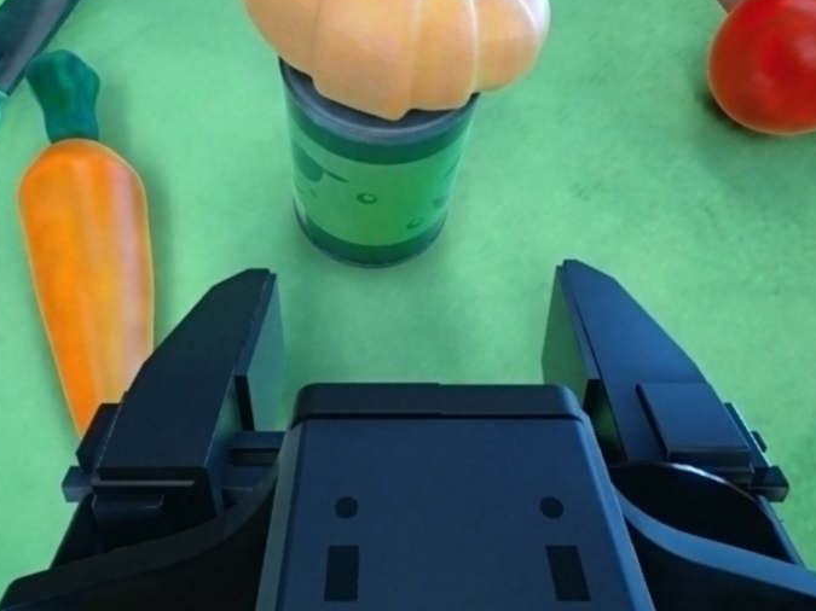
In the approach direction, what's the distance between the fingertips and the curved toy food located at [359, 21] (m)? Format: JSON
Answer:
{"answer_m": 0.012}
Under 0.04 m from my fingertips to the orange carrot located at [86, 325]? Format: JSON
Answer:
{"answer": false}
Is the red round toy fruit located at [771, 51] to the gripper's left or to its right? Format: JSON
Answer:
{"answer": "right"}
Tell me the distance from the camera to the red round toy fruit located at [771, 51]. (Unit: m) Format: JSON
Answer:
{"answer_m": 0.188}
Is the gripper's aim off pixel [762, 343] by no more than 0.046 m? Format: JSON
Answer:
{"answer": false}
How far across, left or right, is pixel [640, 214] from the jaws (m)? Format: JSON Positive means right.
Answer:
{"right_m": 0.071}
